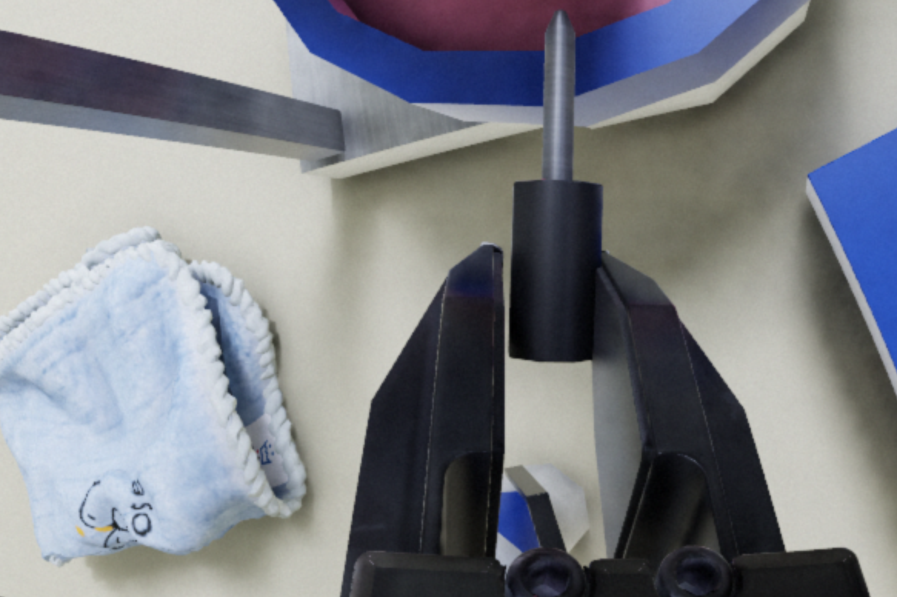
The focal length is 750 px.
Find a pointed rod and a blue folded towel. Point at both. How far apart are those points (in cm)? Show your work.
Pointed rod: pixel (539, 305), depth ≈ 11.2 cm
Blue folded towel: pixel (202, 443), depth ≈ 23.3 cm
Gap across the image ≈ 12.1 cm
Depth gap = 23.3 - 11.2 = 12.1 cm
Total distance = sqrt(gap across the image^2 + depth gap^2) = sqrt(12.1^2 + 12.1^2) = 17.1 cm
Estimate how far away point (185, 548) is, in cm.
23.8
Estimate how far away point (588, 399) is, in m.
0.228
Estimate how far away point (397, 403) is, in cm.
8.6
